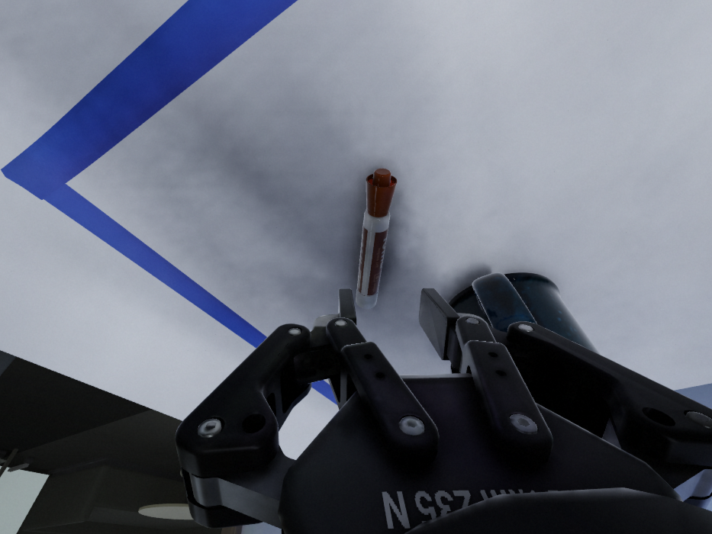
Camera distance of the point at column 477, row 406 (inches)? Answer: Estimated at 3.3 in.
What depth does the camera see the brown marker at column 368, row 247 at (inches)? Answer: 8.3 in.
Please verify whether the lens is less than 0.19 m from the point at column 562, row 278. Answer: No
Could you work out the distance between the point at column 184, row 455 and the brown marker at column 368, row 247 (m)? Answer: About 0.162 m apart.
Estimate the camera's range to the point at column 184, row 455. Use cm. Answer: It's roughly 6.6 cm from the lens.
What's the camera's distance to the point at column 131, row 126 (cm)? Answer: I'd estimate 15.7 cm.
